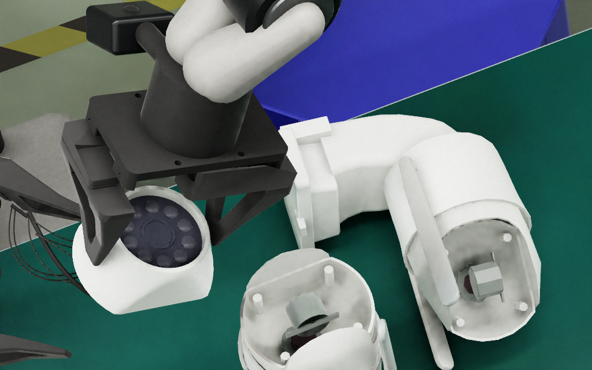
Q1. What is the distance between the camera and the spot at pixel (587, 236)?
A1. roughly 4.5 feet

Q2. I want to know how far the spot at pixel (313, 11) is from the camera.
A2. roughly 3.1 feet

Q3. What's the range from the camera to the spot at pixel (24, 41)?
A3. roughly 8.2 feet

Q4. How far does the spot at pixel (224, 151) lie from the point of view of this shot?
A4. roughly 3.3 feet

